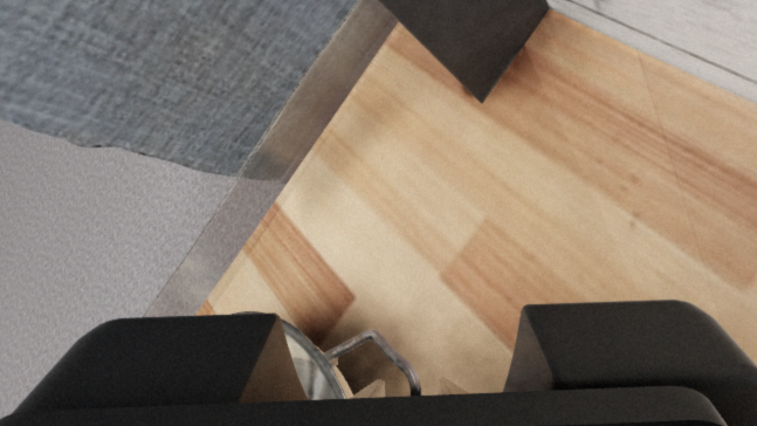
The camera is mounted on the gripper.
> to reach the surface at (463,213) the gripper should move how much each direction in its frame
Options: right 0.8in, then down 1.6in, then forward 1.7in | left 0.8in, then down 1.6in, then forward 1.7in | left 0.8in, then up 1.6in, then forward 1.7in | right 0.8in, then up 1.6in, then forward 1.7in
right 0.8in, then up 1.6in, then forward 1.7in
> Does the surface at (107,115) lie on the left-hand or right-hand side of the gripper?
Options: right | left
left
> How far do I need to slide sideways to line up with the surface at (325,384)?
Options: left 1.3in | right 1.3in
left 1.3in
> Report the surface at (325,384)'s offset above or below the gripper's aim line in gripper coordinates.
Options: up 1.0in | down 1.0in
down 1.0in
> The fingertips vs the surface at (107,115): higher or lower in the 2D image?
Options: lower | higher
lower
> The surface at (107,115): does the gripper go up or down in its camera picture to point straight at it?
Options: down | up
up
